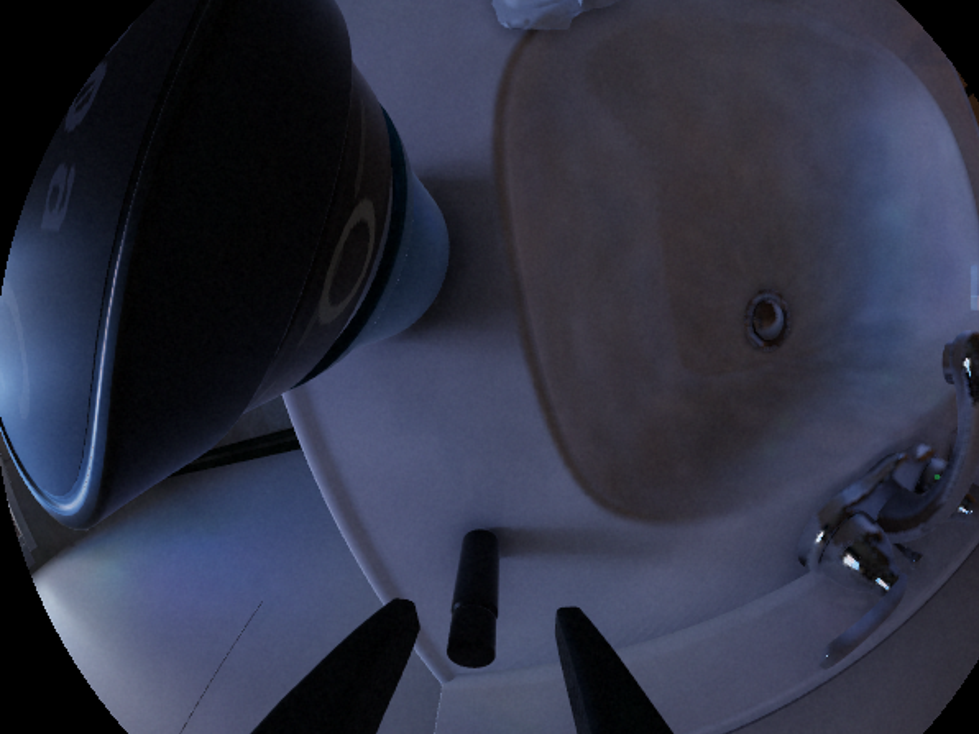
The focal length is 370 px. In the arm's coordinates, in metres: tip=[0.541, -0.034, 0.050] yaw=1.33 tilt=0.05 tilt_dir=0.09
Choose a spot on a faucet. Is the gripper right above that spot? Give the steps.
Faucet: at (896, 500)
Where the gripper would land: (493, 527)
Error right in the image ≈ 0.246 m
Error up in the image ≈ -0.007 m (as if seen from straight overhead; perspective puts the point's pixel above the landing spot)
Image right, in the arm's axes = (cos(yaw), sin(yaw)) = (cos(1.33), sin(1.33)) = (0.238, 0.971)
Image up, in the arm's axes = (-sin(yaw), cos(yaw)) = (-0.971, 0.238)
Move = error right · image right + error up · image up = 0.246 · (0.238, 0.971) + (-0.007) · (-0.971, 0.238) = (0.065, 0.237) m
New position = tip + move = (0.541, -0.034) + (0.065, 0.237) = (0.606, 0.203) m
Distance to move = √(0.065² + 0.237²) = 0.246 m
Lined up (within 0.02 m)? 0.246 ≥ 0.02, so no
